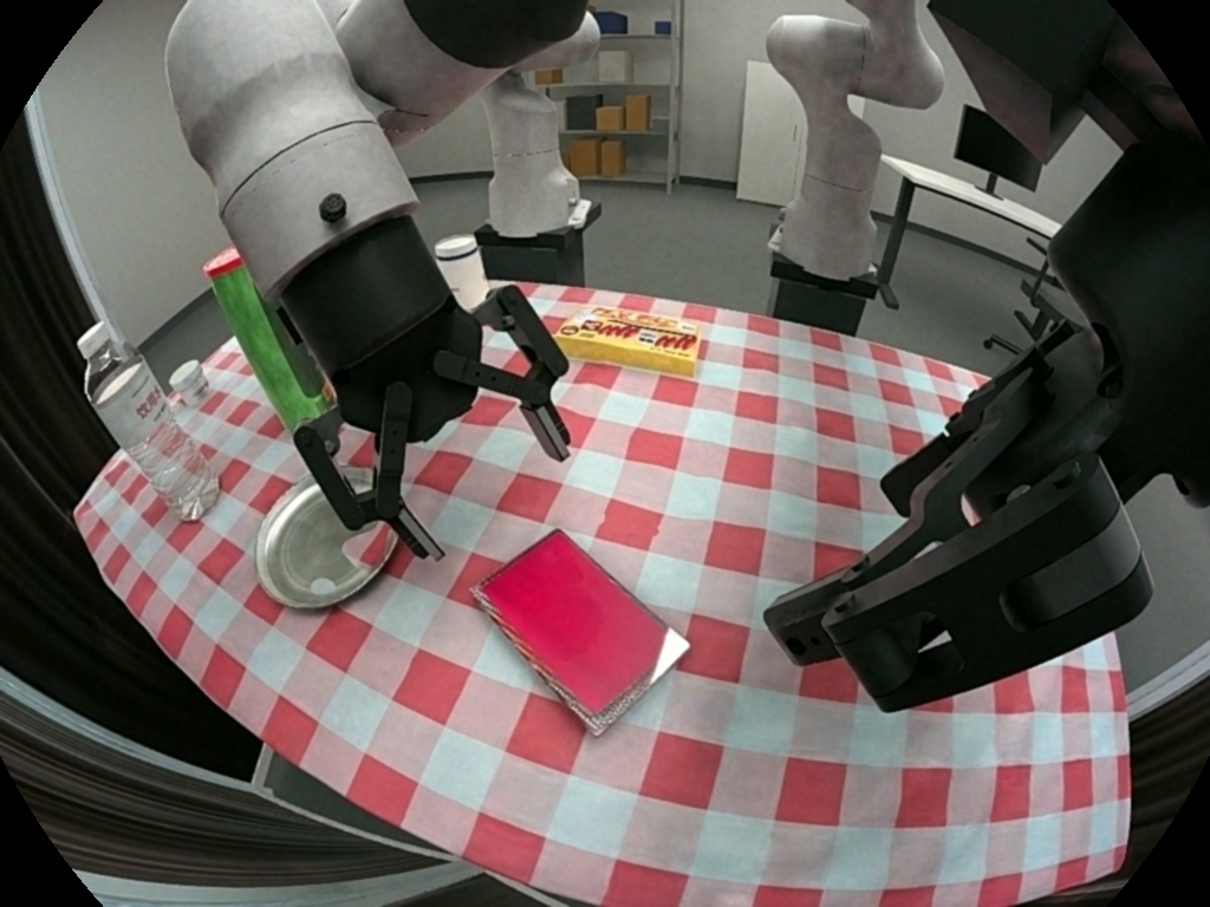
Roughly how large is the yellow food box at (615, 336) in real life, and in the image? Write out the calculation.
Real span ~ 14.7 cm
Edges: (561, 327), (698, 351)
Apparent span = sqrt((698 - 561)**2 + (351 - 327)**2) = 139 px
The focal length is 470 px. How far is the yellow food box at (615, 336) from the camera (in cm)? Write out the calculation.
Distance = focal length * real span / apparent span = 470 * 14.7 / 139 = 49.7 cm
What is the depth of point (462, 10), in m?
0.120
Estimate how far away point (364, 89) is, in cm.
16.2
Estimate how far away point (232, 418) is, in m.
0.435
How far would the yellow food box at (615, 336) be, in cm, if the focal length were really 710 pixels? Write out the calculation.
Distance = focal length * real span / apparent span = 710 * 14.7 / 139 = 75.1 cm
